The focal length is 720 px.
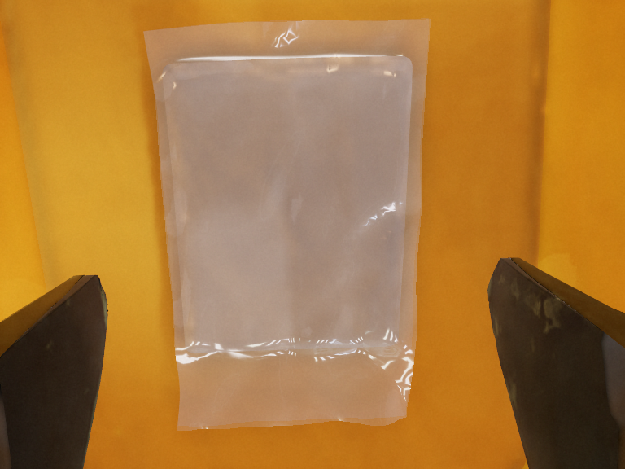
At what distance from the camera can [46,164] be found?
20.1 cm

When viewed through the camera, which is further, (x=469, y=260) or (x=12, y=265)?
(x=469, y=260)

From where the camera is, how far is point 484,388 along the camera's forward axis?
229mm

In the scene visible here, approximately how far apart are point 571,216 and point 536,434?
7.8 cm

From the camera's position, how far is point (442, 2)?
19.3 cm

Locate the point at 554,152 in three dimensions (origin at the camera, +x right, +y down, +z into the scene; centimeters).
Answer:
(6.6, -2.2, 19.6)

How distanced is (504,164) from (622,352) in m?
0.119

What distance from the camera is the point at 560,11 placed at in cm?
18.6

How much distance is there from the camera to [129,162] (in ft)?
0.664

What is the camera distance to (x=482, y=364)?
0.227 metres

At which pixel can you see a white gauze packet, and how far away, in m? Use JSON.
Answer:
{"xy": [274, 190], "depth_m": 0.199}

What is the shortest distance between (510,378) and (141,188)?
0.116 meters

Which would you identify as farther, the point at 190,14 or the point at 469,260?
the point at 469,260

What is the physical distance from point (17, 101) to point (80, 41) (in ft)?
0.078

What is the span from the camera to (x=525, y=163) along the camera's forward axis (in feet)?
0.682

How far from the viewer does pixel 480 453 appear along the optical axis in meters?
0.236

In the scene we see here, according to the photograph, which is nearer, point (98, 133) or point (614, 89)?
point (614, 89)

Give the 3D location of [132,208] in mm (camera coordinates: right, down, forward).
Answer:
(-52, -7, 206)
